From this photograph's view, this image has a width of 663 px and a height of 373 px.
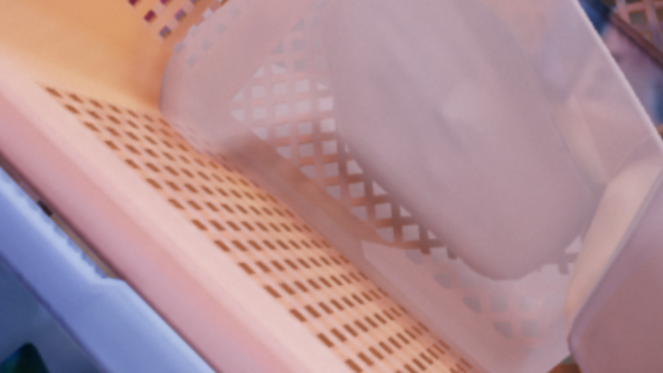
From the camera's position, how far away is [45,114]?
0.191 m

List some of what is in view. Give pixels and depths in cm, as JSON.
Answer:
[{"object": "translucent whitish packaging", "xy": [428, 24], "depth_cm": 28.7}]

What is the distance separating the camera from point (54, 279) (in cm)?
17.2

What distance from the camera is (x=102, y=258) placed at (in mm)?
173

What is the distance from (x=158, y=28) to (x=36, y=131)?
0.110 m

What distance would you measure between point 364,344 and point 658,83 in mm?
167

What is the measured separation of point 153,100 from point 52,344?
103mm

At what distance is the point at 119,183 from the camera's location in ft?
0.599

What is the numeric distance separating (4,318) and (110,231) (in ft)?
0.319

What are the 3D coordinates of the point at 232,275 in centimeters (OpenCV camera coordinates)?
(-2.5, 2.2, 17.7)

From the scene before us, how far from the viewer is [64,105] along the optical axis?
0.210 meters

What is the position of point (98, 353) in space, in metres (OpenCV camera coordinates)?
(-0.054, 0.039, 0.165)

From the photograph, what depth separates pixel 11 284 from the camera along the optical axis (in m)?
0.231

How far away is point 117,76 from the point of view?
10.80 inches

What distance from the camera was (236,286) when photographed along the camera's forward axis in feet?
0.568
